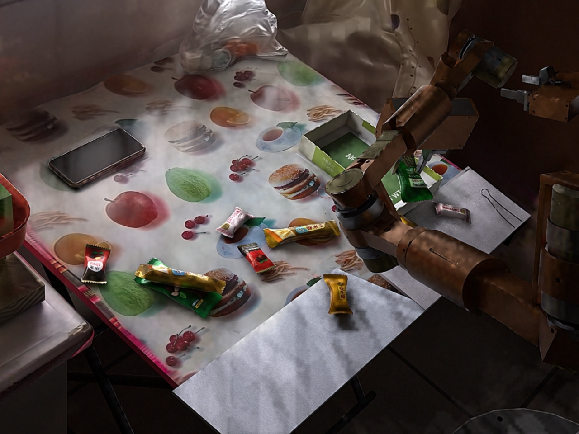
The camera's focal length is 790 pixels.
From this vantage point, how far off is the phone seen at x=112, y=156? Answer in metres. Answer: Roughly 1.44 m
From the camera's point of view, which is nearer: the spot at pixel x=220, y=347 or the green biscuit pack seen at x=413, y=190? Answer: The spot at pixel x=220, y=347
From the camera, how far is the gold snack pack seen at x=167, y=276? Answer in metres. Answer: Roughly 1.24 m
In terms of distance from the camera, by what margin does the clear plastic bag seen at x=234, y=39 exceed the spot at pixel x=413, y=110? Answer in metres. Answer: Roughly 0.57 m
whats closer to the camera the spot at pixel x=568, y=83 or the spot at pixel x=378, y=257 Answer: The spot at pixel x=378, y=257
